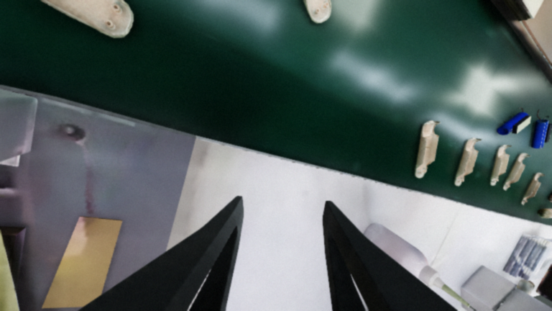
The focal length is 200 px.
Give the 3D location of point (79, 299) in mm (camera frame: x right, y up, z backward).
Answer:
(-168, -123, -175)

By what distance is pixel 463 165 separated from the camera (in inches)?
14.74

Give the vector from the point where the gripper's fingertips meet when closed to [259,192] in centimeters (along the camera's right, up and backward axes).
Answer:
(-2.1, -1.2, -10.8)

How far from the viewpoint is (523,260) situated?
23.10 inches

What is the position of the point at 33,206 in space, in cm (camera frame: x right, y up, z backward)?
(-17.5, -3.7, -14.8)

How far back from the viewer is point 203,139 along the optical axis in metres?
0.185

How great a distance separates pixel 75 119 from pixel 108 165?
38mm

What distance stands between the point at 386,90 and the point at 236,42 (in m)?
0.199

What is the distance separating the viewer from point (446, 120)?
1.100 feet

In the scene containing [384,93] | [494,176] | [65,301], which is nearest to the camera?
[65,301]

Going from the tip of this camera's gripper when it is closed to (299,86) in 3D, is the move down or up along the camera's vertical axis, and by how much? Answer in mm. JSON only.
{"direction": "up", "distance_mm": 101}

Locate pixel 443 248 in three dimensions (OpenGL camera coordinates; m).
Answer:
(0.348, -0.193, -0.425)

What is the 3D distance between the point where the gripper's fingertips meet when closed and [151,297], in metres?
0.072

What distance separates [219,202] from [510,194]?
2.403 ft

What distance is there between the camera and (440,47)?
28.6 cm

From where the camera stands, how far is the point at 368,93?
0.844 ft

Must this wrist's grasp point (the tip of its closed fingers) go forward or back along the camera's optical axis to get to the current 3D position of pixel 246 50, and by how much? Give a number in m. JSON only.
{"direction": "forward", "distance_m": 0.079}

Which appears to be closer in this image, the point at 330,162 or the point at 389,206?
the point at 330,162

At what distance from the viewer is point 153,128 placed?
6.45 inches

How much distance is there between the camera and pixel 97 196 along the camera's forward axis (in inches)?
6.36

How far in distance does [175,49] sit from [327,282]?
1.133 feet

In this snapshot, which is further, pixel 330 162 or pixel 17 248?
pixel 330 162

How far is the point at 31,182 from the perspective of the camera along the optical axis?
0.471ft

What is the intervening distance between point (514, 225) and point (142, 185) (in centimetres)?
86.5

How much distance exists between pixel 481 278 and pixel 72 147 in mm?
818

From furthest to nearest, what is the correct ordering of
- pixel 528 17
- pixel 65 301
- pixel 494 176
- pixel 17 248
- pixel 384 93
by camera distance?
1. pixel 494 176
2. pixel 528 17
3. pixel 384 93
4. pixel 65 301
5. pixel 17 248

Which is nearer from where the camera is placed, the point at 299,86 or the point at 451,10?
the point at 299,86
